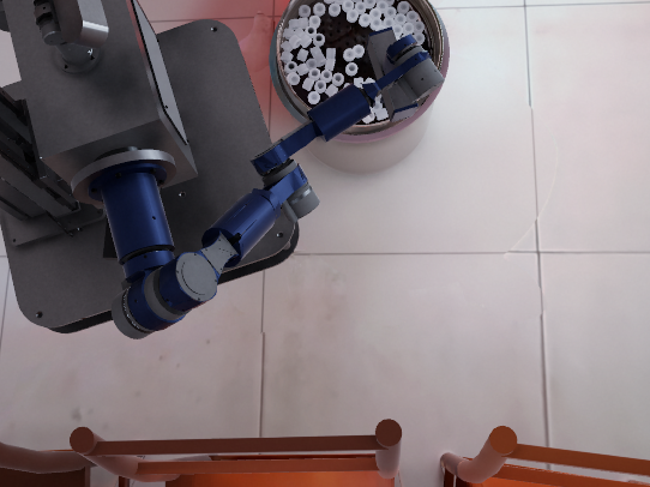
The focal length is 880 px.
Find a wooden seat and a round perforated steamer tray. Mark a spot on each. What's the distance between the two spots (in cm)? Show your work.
Wooden seat: pixel (298, 475), depth ≈ 151.3 cm
Round perforated steamer tray: pixel (336, 34), depth ≈ 180.1 cm
Gap across the image ≈ 81.3 cm
Depth gap = 180.1 − 151.3 = 28.8 cm
Total distance = √(gap across the image² + depth gap²) = √(81.3² + 28.8²) = 86.3 cm
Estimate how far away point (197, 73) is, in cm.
176.0
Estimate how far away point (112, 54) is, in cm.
126.9
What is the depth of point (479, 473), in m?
1.185
